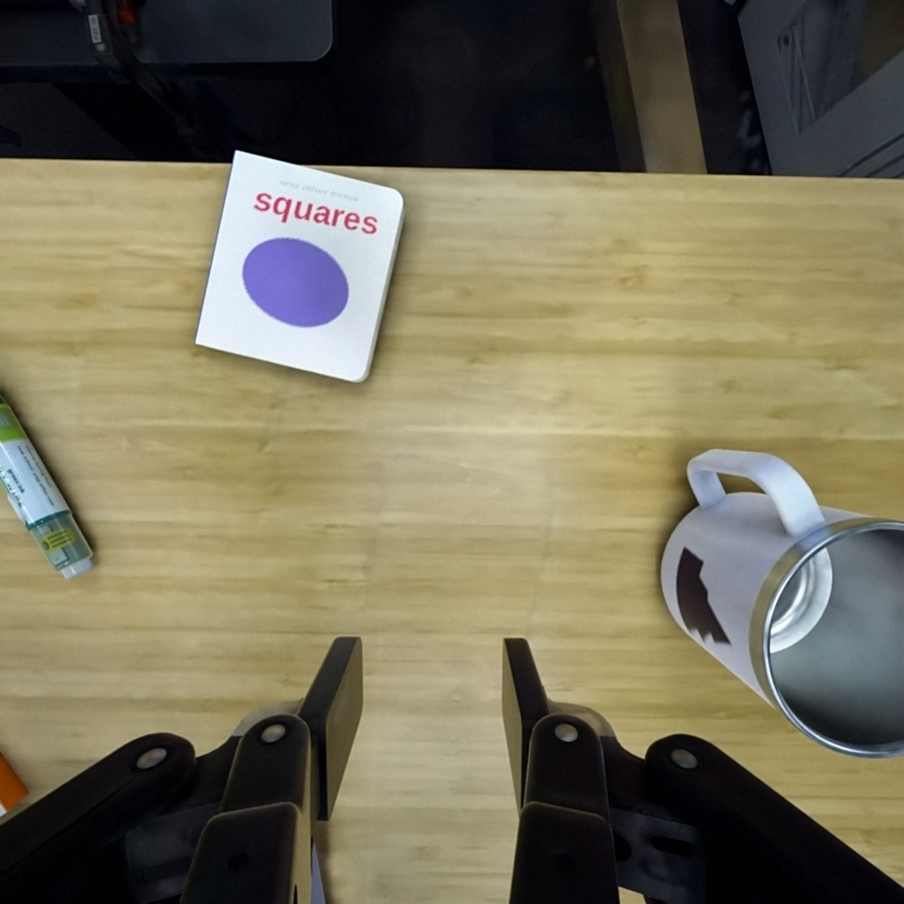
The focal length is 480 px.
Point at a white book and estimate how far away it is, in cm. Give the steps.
Position in the image: (294, 251)
Opposite edges: (278, 364), (322, 171)
Span in the image = √((322 − 278)² + (364 − 171)²) = 198 px
True span ≈ 10.0 cm
Depth = focal length × true span ÷ span in the image = 480 × 10.0 ÷ 198 = 24.2 cm
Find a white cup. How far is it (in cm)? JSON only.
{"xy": [799, 649], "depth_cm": 24.2}
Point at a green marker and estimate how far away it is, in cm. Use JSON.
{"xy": [61, 551], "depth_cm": 24.6}
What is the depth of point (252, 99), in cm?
110.7
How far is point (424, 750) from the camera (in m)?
0.27
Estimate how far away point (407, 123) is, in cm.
111.2
